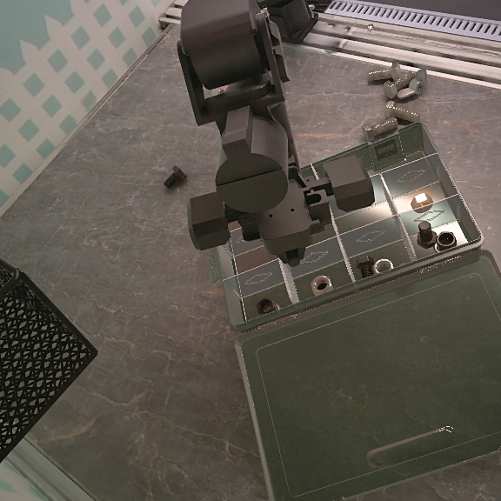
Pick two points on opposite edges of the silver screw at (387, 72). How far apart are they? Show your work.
Physical span ≈ 4.9 cm
Edges: (368, 79), (400, 69)
Apparent span = √((400 - 368)² + (79 - 69)²) = 34 px
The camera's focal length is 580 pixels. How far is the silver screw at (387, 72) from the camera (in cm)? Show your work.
Depth = focal length · physical span / apparent span = 580 · 4.9 / 34 = 83.6 cm
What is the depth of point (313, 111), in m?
0.873
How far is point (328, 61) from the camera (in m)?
0.925
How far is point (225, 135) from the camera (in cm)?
43.9
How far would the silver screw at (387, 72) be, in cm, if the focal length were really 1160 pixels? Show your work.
Depth = focal length · physical span / apparent span = 1160 · 4.9 / 34 = 167.2 cm
